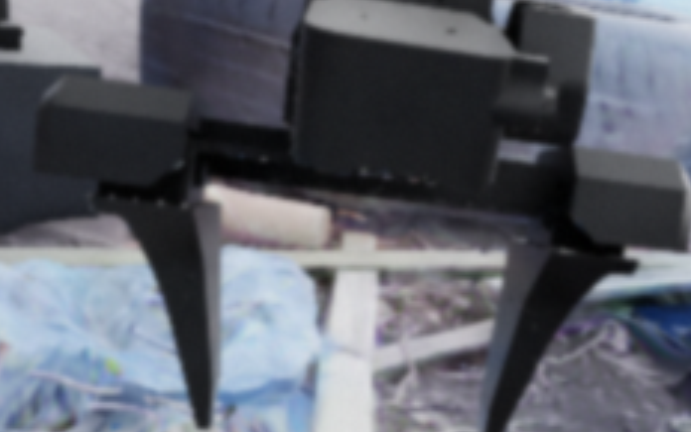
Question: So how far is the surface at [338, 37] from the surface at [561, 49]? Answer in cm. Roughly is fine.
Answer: 5 cm

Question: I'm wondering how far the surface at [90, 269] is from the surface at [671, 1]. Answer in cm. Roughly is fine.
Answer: 135 cm

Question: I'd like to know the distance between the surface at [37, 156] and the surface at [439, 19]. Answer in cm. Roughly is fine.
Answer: 11 cm

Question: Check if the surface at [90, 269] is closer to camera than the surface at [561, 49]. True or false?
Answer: False

